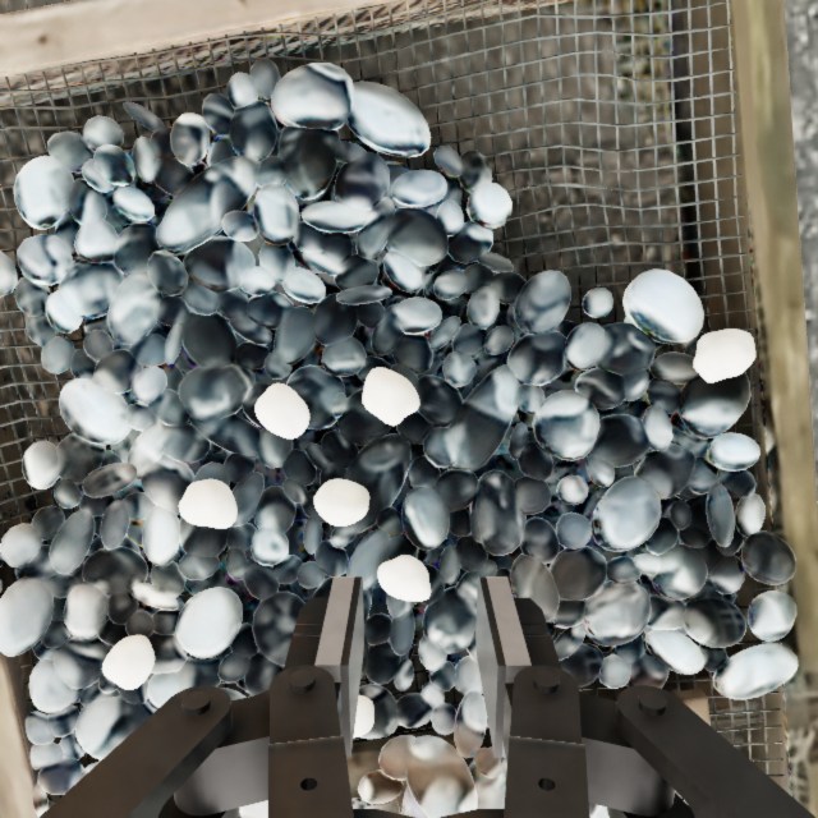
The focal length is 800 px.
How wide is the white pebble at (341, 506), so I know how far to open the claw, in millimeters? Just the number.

23

